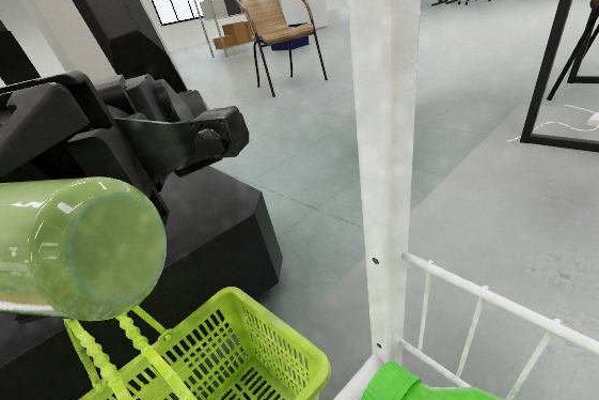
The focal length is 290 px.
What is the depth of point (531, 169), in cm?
98.8
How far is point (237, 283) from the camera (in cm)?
63.3
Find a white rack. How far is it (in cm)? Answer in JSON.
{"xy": [375, 47], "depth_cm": 8.1}
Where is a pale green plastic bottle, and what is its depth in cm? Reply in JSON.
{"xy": [24, 271], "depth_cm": 8.7}
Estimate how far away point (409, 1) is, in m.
0.076
